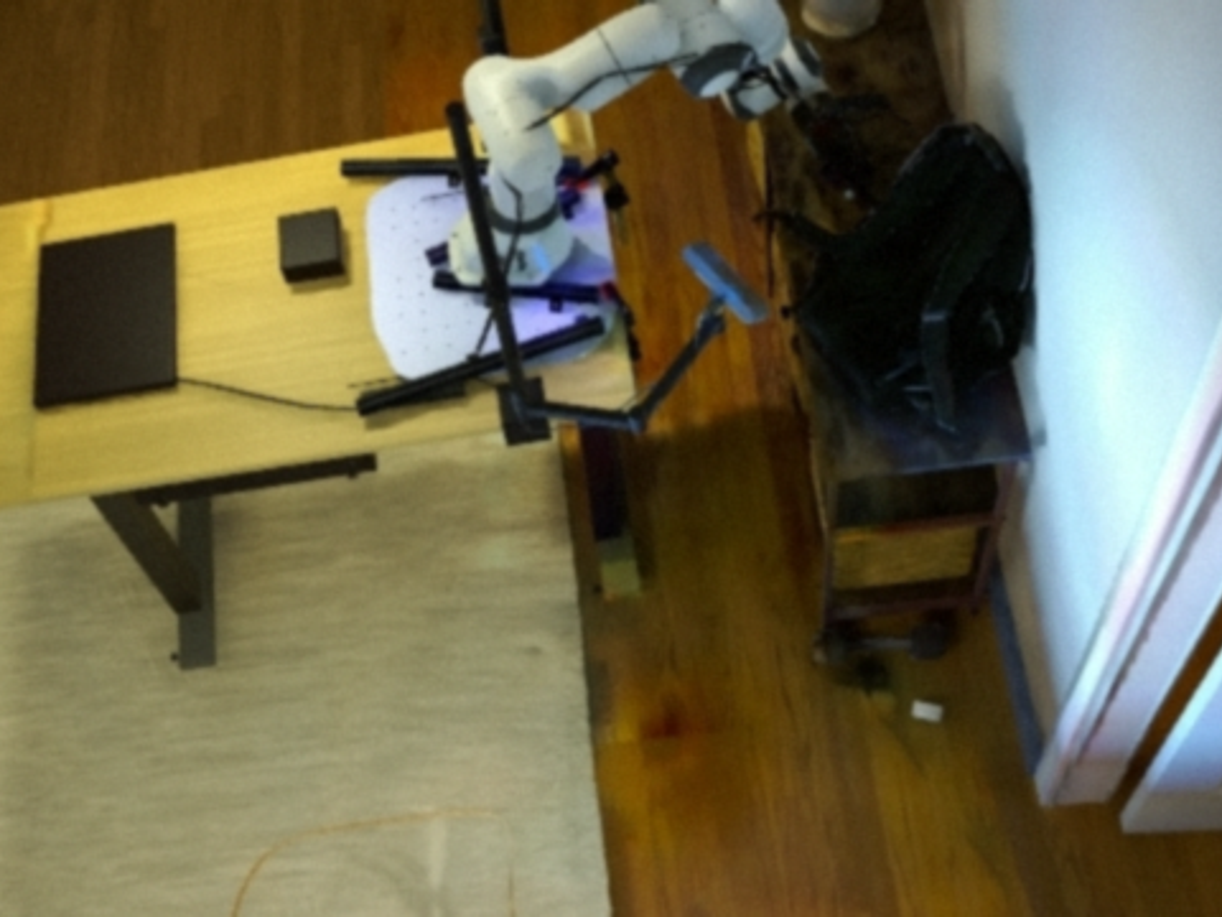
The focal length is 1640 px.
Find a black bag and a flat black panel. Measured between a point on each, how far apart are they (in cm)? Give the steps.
Black bag: at (917, 299), depth ~ 285.6 cm
Flat black panel: at (95, 329), depth ~ 305.8 cm
Offset across the image ~ 147.6 cm
Depth offset = 305.8 - 285.6 = 20.2 cm
Distance = sqrt(offset across the image**2 + depth offset**2) = sqrt(147.6**2 + 20.2**2) = 149.0 cm
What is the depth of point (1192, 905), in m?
3.123
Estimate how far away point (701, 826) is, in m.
3.362
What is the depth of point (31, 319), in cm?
311.7
